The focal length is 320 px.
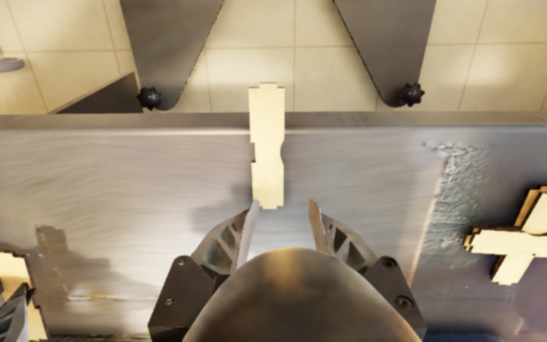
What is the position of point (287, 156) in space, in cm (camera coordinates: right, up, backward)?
(0.9, 0.9, -21.4)

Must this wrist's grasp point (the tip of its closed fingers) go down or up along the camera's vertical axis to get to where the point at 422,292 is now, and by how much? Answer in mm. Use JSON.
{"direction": "down", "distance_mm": 87}

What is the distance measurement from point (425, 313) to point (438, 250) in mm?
76

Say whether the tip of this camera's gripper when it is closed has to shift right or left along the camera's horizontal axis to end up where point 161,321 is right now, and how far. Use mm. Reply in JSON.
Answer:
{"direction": "left", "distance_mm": 39}

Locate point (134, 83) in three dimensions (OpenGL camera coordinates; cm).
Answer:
(-40.2, 25.4, -92.3)

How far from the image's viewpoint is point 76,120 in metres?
0.219

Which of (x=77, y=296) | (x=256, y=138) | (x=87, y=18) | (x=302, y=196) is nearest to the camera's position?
(x=256, y=138)

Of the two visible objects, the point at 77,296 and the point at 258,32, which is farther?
the point at 258,32

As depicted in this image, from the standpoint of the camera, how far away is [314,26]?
0.865 metres

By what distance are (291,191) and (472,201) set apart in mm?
132

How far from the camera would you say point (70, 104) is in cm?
63.7

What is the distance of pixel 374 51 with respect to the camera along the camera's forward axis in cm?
84.4

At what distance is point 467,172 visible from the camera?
22.0 centimetres

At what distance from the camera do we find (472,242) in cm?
23.4

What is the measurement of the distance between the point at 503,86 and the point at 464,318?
0.908 meters

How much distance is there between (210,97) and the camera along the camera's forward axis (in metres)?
0.959

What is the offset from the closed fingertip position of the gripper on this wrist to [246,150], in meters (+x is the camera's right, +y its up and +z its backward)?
(-0.021, 0.032, -0.021)

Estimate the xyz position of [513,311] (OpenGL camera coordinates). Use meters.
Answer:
(0.218, -0.128, -0.289)

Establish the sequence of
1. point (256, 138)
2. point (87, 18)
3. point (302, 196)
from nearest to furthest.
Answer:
point (256, 138)
point (302, 196)
point (87, 18)

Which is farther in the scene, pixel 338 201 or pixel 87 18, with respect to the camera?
pixel 87 18

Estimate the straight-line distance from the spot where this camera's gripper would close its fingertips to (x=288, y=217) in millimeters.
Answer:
50

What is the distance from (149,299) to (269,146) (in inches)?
7.27

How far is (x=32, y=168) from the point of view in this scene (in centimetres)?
21.9

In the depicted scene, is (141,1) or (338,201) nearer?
(338,201)

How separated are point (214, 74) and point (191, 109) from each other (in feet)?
0.421

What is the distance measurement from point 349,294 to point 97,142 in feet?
0.707

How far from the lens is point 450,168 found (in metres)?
0.218
